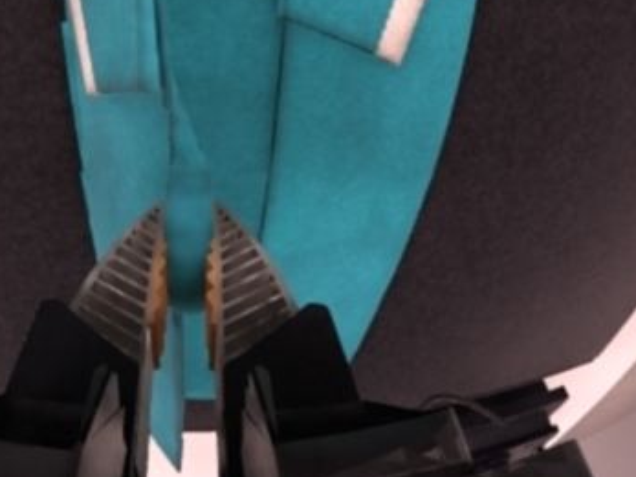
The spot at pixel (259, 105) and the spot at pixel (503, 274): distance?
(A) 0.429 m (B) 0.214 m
B
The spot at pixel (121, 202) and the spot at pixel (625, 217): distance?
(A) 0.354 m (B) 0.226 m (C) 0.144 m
A
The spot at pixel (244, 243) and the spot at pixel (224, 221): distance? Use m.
0.010 m
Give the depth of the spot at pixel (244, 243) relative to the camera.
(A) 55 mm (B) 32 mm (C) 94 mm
C
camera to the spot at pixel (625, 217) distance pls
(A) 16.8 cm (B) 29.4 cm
B
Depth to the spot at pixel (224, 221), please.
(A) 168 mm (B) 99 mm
B
